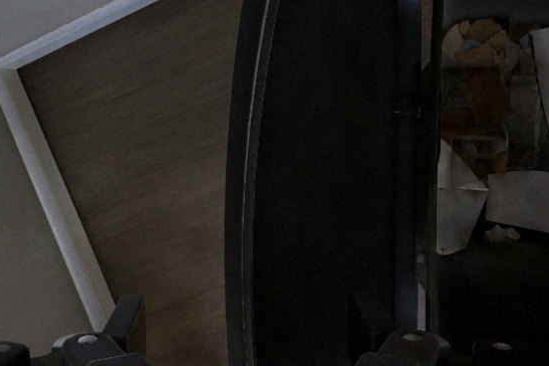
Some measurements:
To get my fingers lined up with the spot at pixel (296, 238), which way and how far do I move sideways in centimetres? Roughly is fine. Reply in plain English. Roughly 3 centimetres to the right for the spot at pixel (296, 238).
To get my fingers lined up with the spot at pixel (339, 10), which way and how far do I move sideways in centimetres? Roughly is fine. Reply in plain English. Roughly 6 centimetres to the right for the spot at pixel (339, 10).
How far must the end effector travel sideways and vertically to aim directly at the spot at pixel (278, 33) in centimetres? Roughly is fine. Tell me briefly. Translate 2 centimetres to the right and 10 centimetres up.
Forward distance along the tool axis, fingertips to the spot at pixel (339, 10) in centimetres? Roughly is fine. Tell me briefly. Around 18 centimetres to go.
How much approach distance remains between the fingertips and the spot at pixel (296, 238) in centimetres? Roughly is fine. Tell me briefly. I'd say 13 centimetres.
